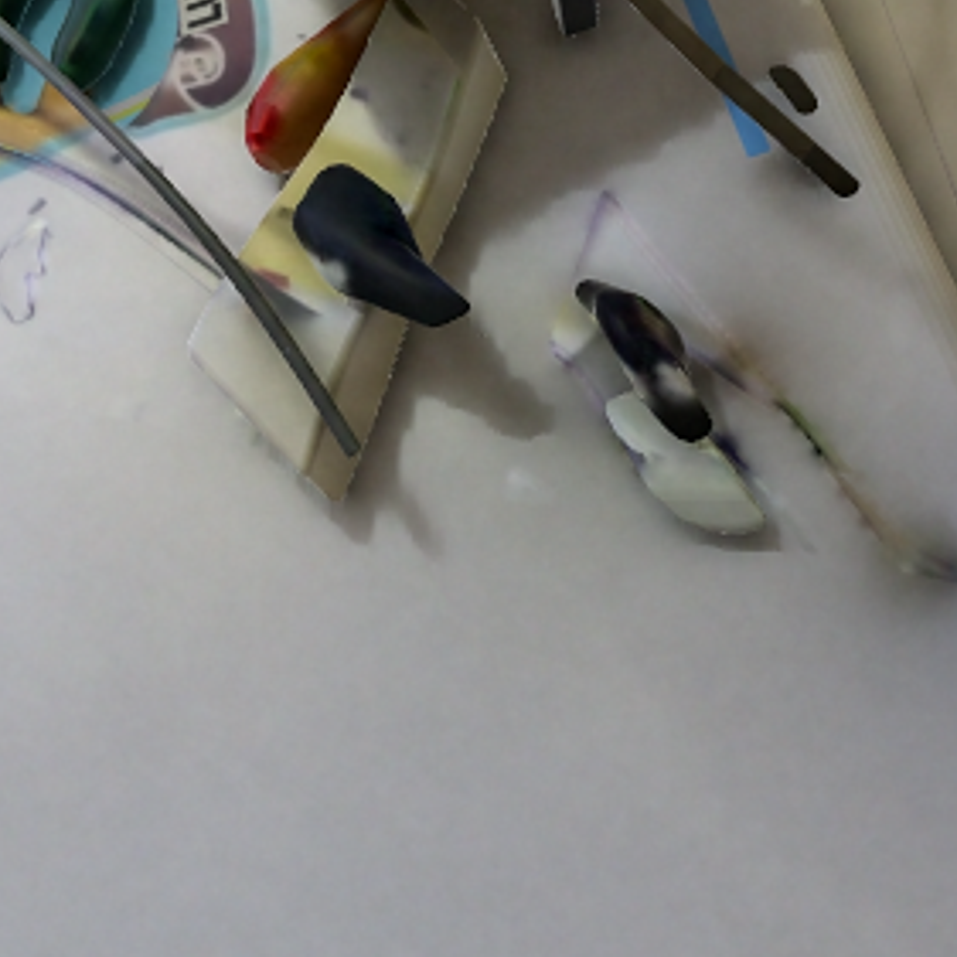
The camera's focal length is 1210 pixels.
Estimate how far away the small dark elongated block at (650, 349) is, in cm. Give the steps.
True span ≈ 6.0 cm
Opposite edges: (607, 283), (705, 435)
Span in the image = √((705 − 607)² + (435 − 283)²) = 181 px
Depth = focal length × true span ÷ span in the image = 1210 × 6.0 ÷ 181 = 40.1 cm
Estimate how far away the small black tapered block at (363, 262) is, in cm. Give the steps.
True span ≈ 3.1 cm
Opposite edges: (331, 285), (411, 229)
Span in the image = √((411 − 331)² + (285 − 229)²) = 98 px
Depth = focal length × true span ÷ span in the image = 1210 × 3.1 ÷ 98 = 38.3 cm
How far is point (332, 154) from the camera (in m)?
0.416
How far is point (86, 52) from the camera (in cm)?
46.2
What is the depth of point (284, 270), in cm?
39.8
